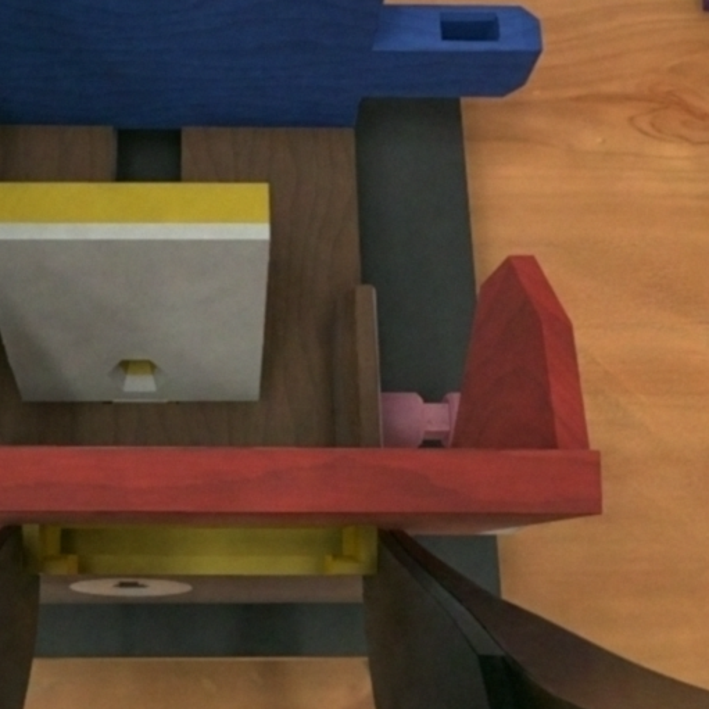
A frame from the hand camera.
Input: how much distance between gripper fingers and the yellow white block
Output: 5.2 cm
